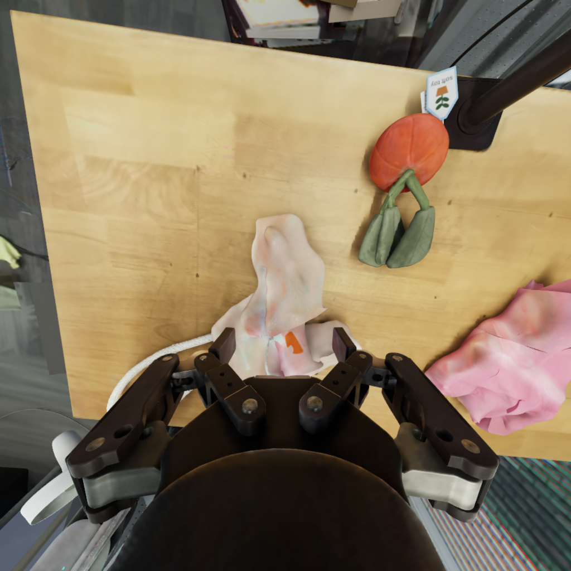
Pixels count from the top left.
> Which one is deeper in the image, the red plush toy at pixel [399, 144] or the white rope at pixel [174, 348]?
white rope
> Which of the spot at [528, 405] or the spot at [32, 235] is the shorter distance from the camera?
spot at [528, 405]
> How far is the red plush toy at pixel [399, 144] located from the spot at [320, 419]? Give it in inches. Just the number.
10.5
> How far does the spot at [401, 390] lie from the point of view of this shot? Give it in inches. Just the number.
3.7
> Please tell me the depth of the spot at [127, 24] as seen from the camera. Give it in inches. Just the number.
36.0
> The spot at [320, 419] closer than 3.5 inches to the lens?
yes
